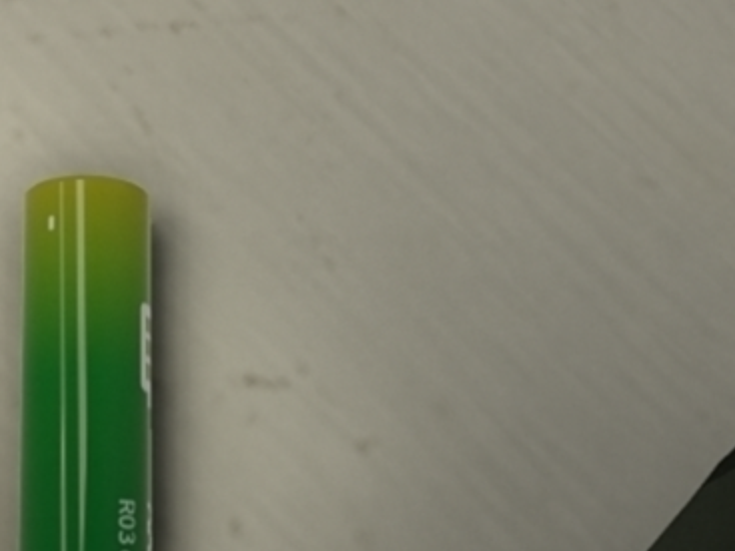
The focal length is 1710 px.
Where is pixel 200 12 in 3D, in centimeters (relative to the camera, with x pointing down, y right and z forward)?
(-2.3, -1.5, 14.9)

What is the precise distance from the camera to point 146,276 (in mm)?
136

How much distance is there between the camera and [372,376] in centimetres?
14.2

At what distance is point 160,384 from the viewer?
141mm

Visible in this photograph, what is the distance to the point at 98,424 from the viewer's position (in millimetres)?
129

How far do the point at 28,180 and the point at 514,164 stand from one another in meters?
0.042

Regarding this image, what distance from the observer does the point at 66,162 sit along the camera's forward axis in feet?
0.474

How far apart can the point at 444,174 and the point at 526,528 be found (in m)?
0.031

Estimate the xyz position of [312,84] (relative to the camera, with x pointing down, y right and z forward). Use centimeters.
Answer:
(-1.7, -0.5, 14.8)

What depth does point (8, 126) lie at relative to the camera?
5.70 inches

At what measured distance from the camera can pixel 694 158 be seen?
150 mm

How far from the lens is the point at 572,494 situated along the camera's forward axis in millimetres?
142

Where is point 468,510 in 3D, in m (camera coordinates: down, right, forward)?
(0.019, 0.008, 0.140)

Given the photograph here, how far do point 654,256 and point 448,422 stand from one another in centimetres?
2.3

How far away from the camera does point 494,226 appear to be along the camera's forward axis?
0.147m
